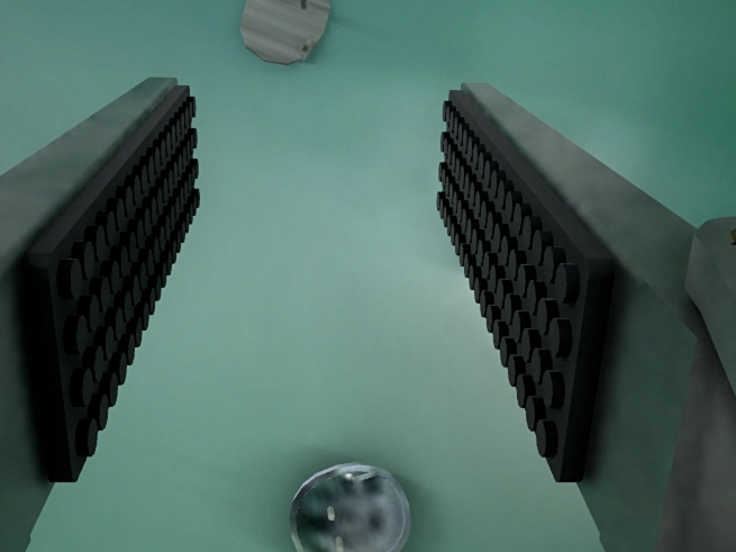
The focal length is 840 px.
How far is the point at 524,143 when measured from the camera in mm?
94

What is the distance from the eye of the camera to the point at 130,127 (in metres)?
0.096

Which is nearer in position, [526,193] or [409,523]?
[526,193]

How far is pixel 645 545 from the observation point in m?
0.057

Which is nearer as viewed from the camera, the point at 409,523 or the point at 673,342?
the point at 673,342

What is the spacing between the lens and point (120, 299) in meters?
0.081

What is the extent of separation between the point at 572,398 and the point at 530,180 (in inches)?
0.98

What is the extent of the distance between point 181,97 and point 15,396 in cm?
6.9

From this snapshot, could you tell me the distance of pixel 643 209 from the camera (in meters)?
0.073

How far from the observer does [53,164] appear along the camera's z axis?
0.080 meters

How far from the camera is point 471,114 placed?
0.368 ft

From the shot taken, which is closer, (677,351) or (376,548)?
(677,351)

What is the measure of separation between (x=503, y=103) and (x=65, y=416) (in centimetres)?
7.4

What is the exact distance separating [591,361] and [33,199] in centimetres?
4.8

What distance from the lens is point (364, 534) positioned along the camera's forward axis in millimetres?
187

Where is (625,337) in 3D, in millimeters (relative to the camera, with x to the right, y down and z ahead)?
(19, 4, 61)

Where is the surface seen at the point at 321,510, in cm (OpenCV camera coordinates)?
(-1.0, 5.2, 18.8)

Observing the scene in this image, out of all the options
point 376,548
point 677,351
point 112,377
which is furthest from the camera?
point 376,548

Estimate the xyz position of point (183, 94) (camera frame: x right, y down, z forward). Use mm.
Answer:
(-27, -26, 122)

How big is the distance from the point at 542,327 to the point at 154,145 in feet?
0.171

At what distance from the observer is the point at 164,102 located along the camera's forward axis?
113 mm

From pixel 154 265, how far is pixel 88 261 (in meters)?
0.034

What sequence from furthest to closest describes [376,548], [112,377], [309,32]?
1. [309,32]
2. [376,548]
3. [112,377]
